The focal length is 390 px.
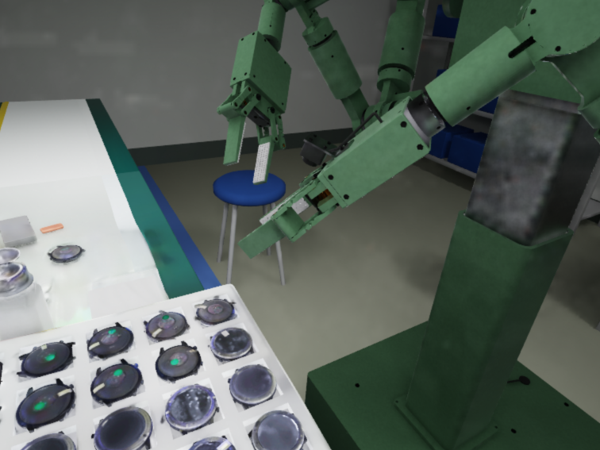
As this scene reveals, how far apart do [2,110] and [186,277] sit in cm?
141.1

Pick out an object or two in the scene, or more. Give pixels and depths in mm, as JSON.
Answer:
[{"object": "black round watch case", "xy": [130, 378], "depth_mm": 424}, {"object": "loose watch case", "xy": [55, 256], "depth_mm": 691}]

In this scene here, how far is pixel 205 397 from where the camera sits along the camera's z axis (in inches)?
16.09

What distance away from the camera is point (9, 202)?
879 millimetres

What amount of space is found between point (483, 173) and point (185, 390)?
0.56 m

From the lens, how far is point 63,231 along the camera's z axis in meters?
0.79

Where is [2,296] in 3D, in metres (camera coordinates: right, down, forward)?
(-0.345, 0.083, 0.459)

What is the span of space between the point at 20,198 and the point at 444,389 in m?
1.03

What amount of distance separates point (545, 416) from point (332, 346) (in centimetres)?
76.0

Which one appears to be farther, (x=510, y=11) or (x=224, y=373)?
(x=510, y=11)

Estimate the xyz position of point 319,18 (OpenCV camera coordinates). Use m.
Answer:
(0.036, -0.376, 0.720)

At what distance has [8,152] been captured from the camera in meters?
1.15

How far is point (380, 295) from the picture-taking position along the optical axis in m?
1.87

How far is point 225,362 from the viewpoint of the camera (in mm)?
466

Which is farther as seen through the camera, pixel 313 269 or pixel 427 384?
pixel 313 269

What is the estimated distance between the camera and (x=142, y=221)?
83.9 cm

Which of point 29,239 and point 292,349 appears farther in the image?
point 292,349

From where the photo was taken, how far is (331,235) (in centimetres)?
235.2
